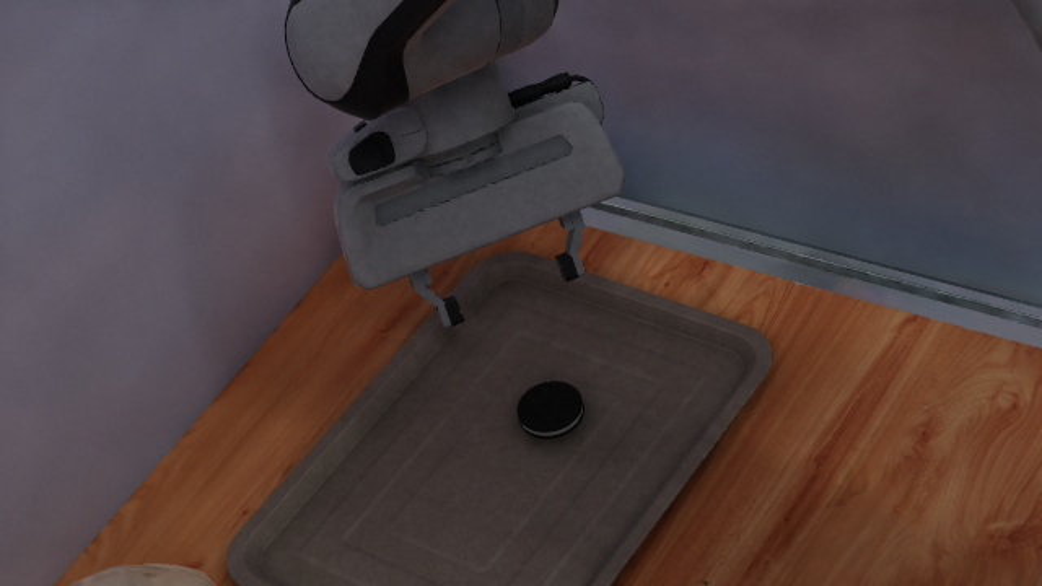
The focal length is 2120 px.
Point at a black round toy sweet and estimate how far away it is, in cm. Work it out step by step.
Location: (554, 414)
Edge pixels: (517, 418), (582, 402)
Apparent span = sqrt((582 - 517)^2 + (418 - 402)^2) = 67 px
Real span ≈ 4.7 cm
Distance from the camera = focal length * real span / apparent span = 2120 * 4.7 / 67 = 148.7 cm
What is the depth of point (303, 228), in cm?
162.4
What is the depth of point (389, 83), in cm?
128.1
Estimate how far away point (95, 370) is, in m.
1.462
